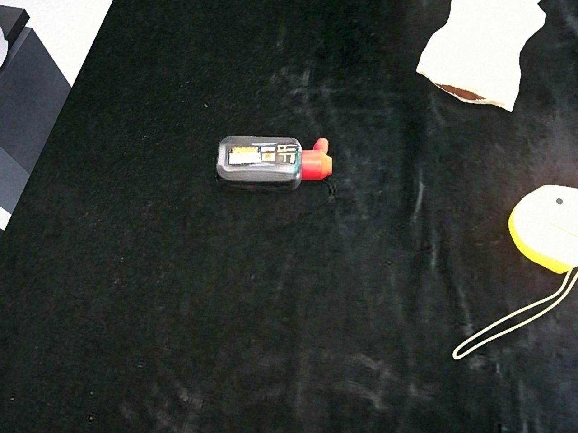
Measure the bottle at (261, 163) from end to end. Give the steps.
True size ~ 7.8 cm
Endpoints: (216, 163), (301, 164)
Size in pixels = sqrt((301 - 216)**2 + (164 - 163)**2) = 85 px
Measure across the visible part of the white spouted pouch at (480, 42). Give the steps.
True size ~ 8.9 cm
Endpoints: (440, 28), (519, 57)
Size in pixels = sqrt((519 - 440)**2 + (57 - 28)**2) = 84 px
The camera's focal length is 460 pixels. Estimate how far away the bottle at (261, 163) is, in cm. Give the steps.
Distance from the camera = focal length * true size / size in pixels = 460 * 7.8 / 85 = 42.2 cm
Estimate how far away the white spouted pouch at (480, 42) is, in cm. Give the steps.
Distance from the camera = focal length * true size / size in pixels = 460 * 8.9 / 84 = 48.7 cm
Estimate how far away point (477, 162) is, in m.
0.457
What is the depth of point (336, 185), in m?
0.450
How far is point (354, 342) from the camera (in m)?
0.386
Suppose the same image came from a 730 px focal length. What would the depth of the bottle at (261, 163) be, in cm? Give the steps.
Distance from the camera = focal length * true size / size in pixels = 730 * 7.8 / 85 = 67.0 cm
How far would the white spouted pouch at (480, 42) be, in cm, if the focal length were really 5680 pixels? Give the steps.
Distance from the camera = focal length * true size / size in pixels = 5680 * 8.9 / 84 = 601.8 cm
